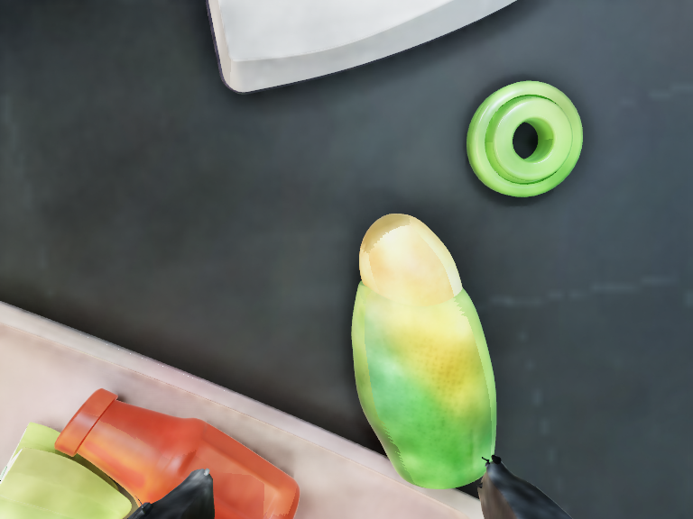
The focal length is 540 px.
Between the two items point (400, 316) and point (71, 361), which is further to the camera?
point (71, 361)

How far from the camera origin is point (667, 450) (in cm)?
19.3

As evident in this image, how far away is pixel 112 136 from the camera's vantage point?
17.1 centimetres

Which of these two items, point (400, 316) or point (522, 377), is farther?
point (522, 377)

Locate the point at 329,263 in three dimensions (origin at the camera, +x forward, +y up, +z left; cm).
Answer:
(17.9, -0.1, 0.6)

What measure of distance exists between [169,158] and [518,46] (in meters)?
0.115

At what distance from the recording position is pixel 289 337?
18.4 centimetres

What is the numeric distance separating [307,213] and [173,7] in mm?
75

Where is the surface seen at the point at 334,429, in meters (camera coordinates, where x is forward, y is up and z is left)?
(0.191, -0.061, 0.004)

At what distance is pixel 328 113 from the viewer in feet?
0.557

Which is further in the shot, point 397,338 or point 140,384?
point 140,384

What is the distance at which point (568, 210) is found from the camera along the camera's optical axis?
176 millimetres

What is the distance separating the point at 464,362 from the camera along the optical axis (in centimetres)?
14.9

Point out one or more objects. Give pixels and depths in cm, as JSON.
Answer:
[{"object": "green ring", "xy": [539, 175], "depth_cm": 16.0}, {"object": "green yellow food", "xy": [442, 398], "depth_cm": 14.9}]

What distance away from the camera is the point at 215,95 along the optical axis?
169mm

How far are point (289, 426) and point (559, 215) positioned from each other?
113 millimetres

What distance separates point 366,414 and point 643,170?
4.66 inches

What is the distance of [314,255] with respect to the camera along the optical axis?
17.9 centimetres
